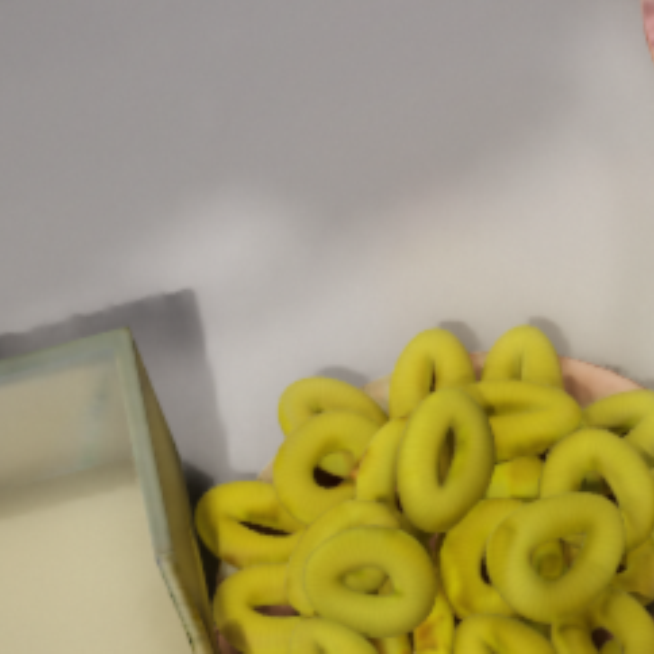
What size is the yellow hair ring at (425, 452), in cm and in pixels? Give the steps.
True size ≈ 2.7 cm
Edges: (447, 389), (447, 532)
Size in pixels = 532 − 389 = 143 px
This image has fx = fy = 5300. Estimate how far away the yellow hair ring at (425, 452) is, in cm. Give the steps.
Distance = focal length × true size ÷ size in pixels = 5300 × 2.7 ÷ 143 = 100.1 cm
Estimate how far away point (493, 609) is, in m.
0.966
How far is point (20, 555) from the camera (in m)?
0.995
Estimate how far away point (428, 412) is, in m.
0.973
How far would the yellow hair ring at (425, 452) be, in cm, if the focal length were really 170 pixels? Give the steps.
Distance = focal length × true size ÷ size in pixels = 170 × 2.7 ÷ 143 = 3.2 cm
